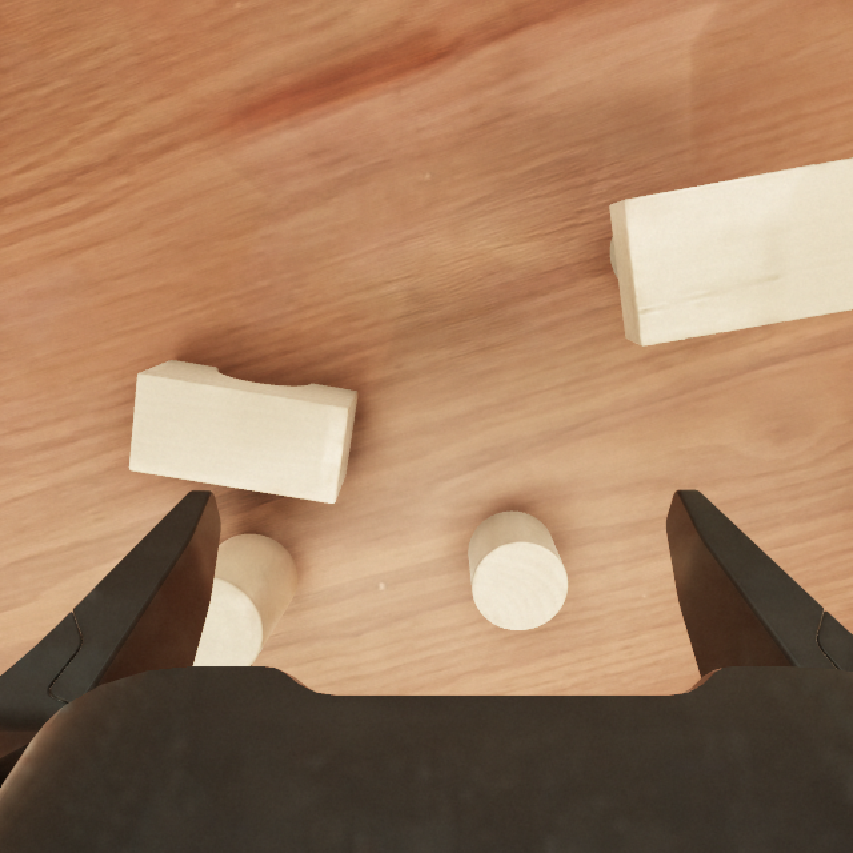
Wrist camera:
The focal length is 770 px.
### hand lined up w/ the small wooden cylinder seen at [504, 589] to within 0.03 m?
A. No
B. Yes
A. No

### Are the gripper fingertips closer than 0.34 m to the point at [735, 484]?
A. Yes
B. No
A. Yes

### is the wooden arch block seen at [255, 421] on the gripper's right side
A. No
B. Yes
A. No

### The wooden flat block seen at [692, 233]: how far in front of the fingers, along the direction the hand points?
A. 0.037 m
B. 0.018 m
A. 0.037 m

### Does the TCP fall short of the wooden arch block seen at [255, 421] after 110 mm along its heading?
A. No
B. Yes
A. No

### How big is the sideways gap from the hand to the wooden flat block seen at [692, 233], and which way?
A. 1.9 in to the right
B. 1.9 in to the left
A. 1.9 in to the right

